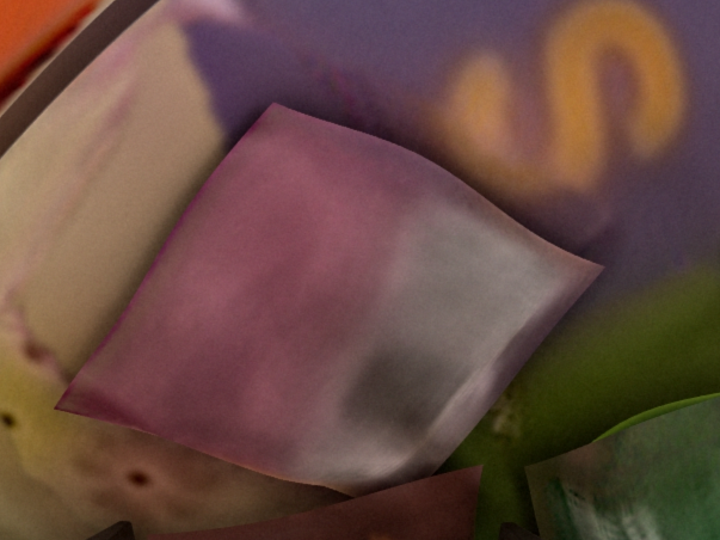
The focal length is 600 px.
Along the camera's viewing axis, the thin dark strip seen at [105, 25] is 0.091 m out.
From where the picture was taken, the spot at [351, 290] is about 0.096 m away.
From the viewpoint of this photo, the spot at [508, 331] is 0.109 m away.
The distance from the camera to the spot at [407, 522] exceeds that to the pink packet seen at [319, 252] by 0.027 m.
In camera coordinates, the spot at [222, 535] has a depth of 0.099 m.
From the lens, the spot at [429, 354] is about 0.103 m away.
